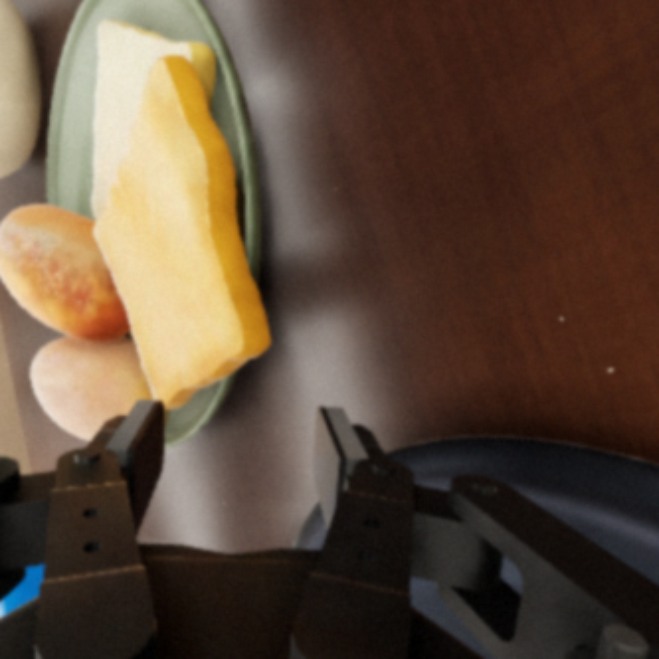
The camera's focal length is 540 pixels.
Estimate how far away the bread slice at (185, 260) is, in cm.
23.8
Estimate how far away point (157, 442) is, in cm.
14.7
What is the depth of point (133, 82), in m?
0.269
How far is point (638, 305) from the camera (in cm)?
12.9
